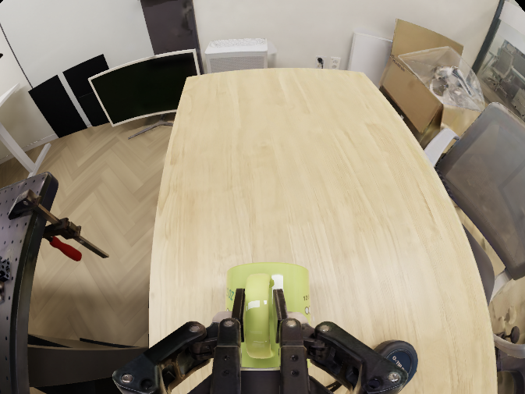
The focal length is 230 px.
The along-axis distance from the fingertips to the surface at (172, 204) works out to 18 cm.
To be level with the surface at (203, 188), the gripper must still advance 20 cm.
Measured from the fingertips, the surface at (457, 324) is 31 cm away.
Laterally, the surface at (203, 188) lies away from the gripper tips by 8 cm to the left.
Taken left-right from the claw, the surface at (172, 204) is located 13 cm to the left.
